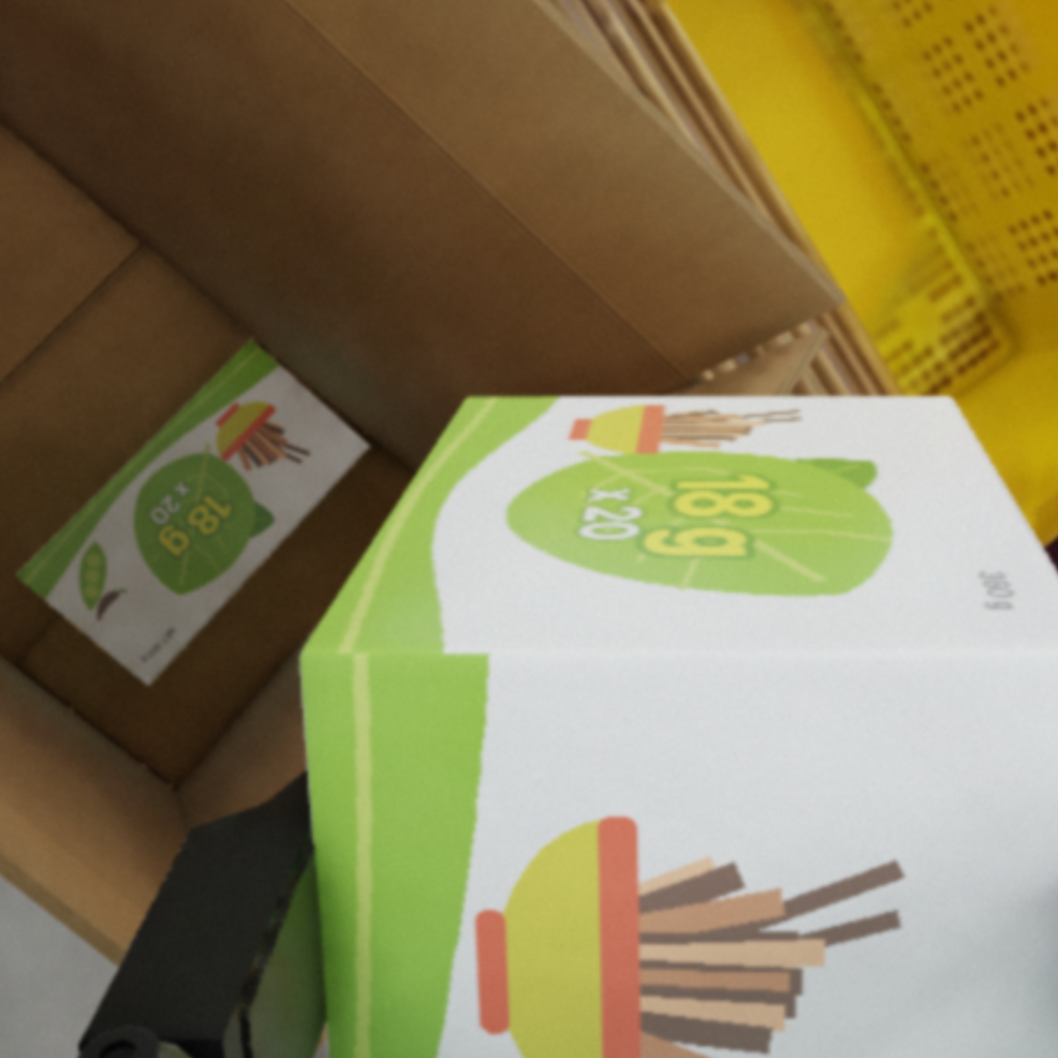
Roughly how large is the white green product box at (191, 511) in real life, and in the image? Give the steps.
Physical size ≈ 13.9 cm
Endpoints: (81, 631), (305, 388)
Size in pixels = √((305 − 81)² + (631 − 388)²) = 330 px
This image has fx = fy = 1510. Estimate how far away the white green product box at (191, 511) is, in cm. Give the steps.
Depth = focal length × physical size / size in pixels = 1510 × 13.9 / 330 = 63.6 cm
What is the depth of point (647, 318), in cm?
44.8
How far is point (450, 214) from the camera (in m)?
0.480
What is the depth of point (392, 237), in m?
0.530
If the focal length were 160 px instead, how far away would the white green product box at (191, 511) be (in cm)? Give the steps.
Depth = focal length × physical size / size in pixels = 160 × 13.9 / 330 = 6.7 cm
